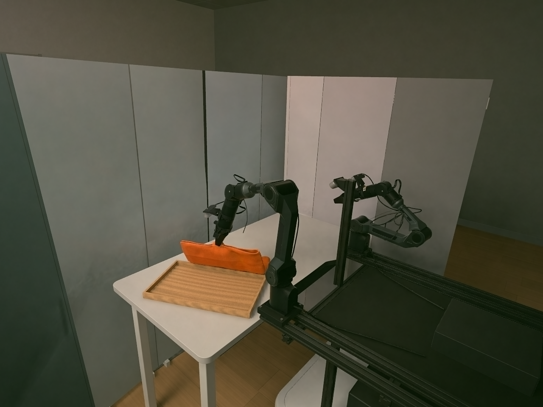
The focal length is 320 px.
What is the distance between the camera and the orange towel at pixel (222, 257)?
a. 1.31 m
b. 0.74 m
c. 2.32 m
a. 1.31 m
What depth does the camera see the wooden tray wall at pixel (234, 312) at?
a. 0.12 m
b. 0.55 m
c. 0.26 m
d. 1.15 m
d. 1.15 m
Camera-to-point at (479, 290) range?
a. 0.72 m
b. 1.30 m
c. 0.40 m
b. 1.30 m
